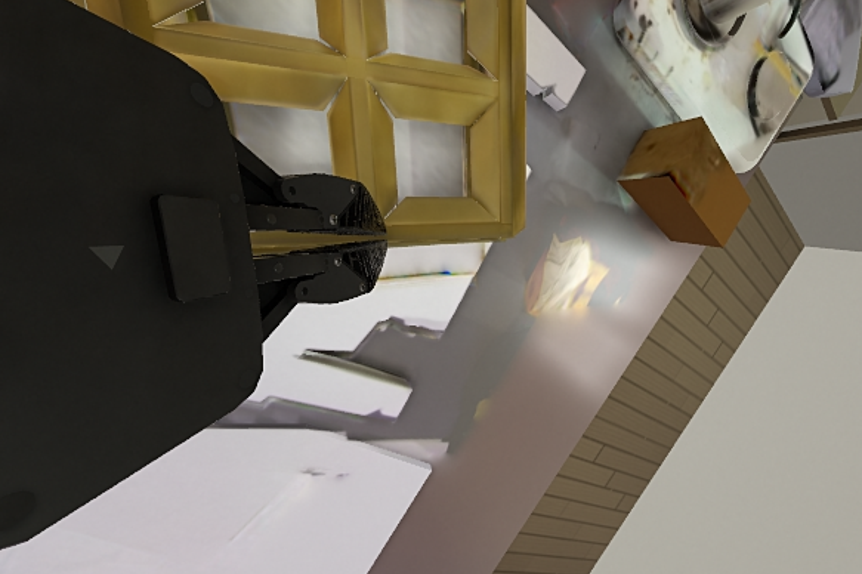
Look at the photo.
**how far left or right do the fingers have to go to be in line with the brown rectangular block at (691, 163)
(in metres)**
To be in line with the brown rectangular block at (691, 163), the fingertips should slide 0.311 m right.

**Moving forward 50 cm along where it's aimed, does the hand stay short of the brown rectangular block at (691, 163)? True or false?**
false

